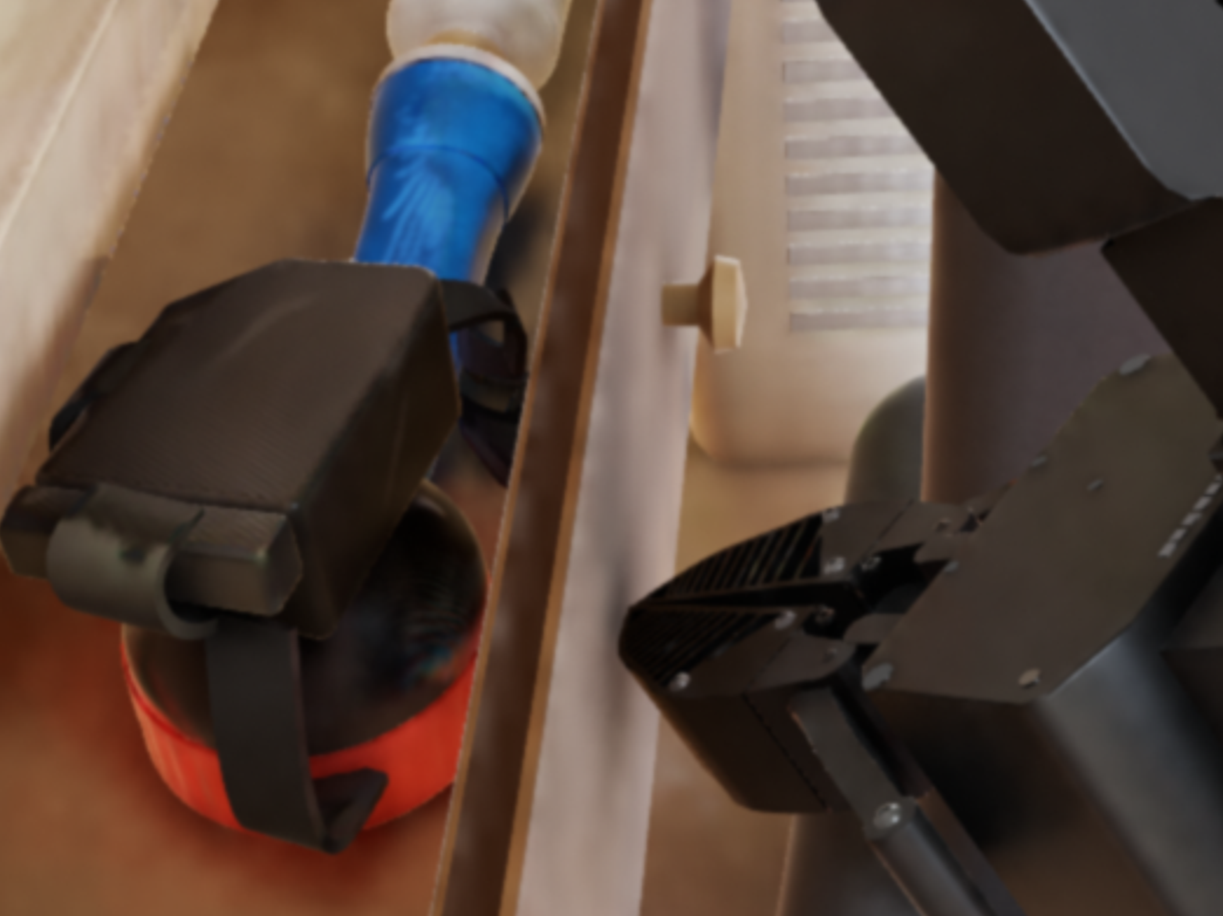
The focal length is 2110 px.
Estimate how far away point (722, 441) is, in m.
1.247
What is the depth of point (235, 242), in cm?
58.6
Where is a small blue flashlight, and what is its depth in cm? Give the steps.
Pixel: (455, 127)
Opposite edges: (365, 145), (531, 176)
Apparent span = sqrt((531 - 365)^2 + (176 - 145)^2) = 169 px
Real span ≈ 4.5 cm
Depth = focal length * real span / apparent span = 2110 * 4.5 / 169 = 56.2 cm
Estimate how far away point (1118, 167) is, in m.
0.216
